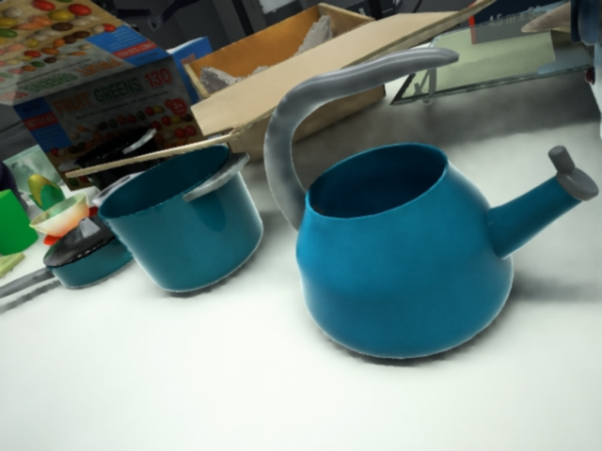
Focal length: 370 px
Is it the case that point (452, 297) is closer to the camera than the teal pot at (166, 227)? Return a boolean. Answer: true
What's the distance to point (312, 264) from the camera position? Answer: about 18.9 centimetres
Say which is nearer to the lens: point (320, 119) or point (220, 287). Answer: point (220, 287)
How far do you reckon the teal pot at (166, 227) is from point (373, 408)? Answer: about 17.7 centimetres
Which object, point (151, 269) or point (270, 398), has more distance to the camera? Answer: point (151, 269)
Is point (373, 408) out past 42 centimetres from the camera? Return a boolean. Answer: false
